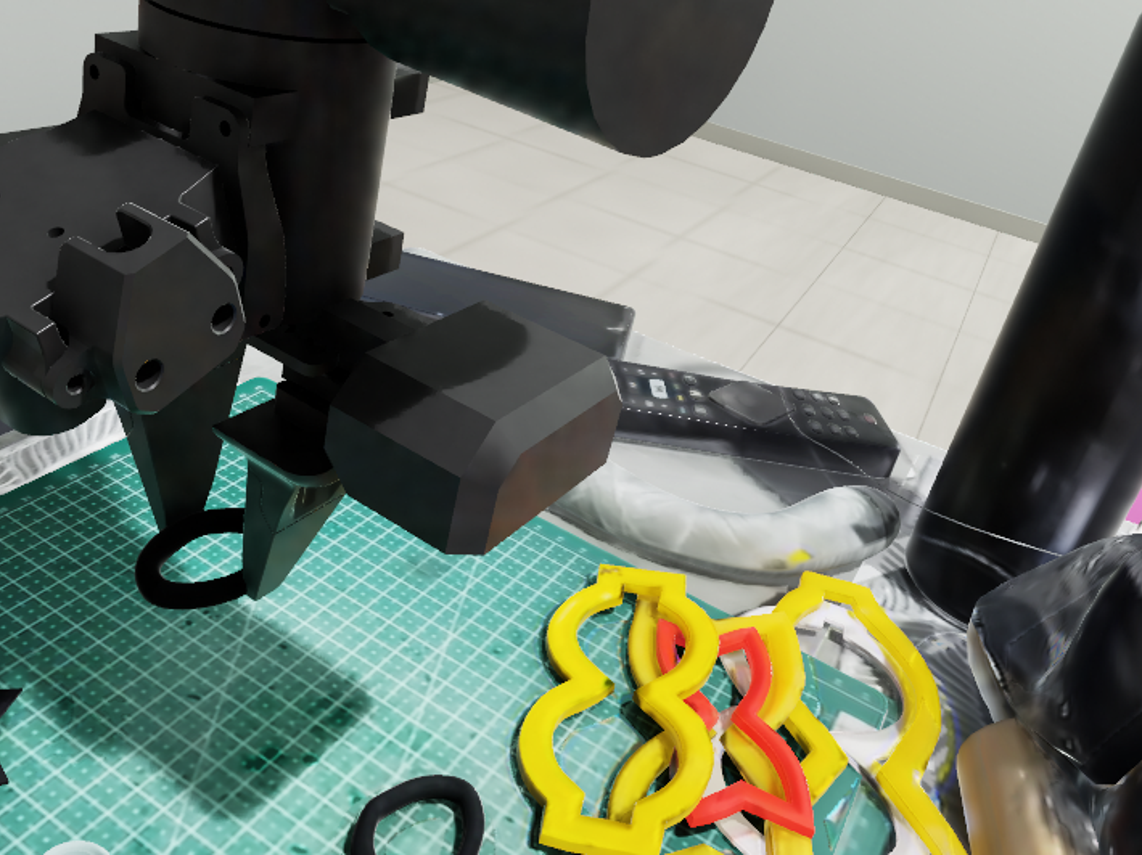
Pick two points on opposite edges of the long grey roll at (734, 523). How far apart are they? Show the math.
Actual size ≈ 13.7 cm
Endpoints: (560, 506), (894, 540)
Size in the image = sqrt((894 - 560)^2 + (540 - 506)^2) = 336 px
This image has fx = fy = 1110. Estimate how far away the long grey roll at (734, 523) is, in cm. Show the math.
Distance = focal length * actual size / size in the image = 1110 * 13.7 / 336 = 45.3 cm
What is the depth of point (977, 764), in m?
0.332
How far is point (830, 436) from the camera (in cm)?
51.6
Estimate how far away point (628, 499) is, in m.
0.437
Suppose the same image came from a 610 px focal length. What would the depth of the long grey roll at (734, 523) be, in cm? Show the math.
Distance = focal length * actual size / size in the image = 610 * 13.7 / 336 = 24.9 cm
